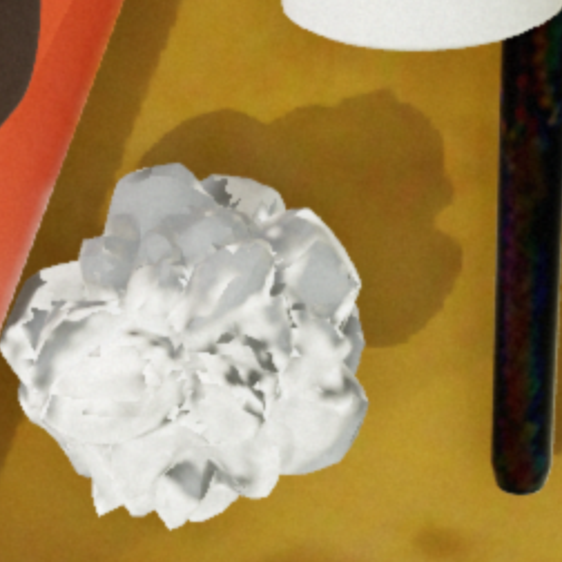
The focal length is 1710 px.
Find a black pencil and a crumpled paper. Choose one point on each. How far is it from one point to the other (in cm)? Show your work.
Black pencil: at (536, 143), depth ≈ 24.7 cm
Crumpled paper: at (192, 293), depth ≈ 22.2 cm
Gap across the image ≈ 5.2 cm
Depth gap = 24.7 - 22.2 = 2.5 cm
Total distance = sqrt(gap across the image^2 + depth gap^2) = sqrt(5.2^2 + 2.5^2) = 5.8 cm
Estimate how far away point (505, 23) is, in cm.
21.0
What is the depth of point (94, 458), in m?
0.23
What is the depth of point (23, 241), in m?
0.22
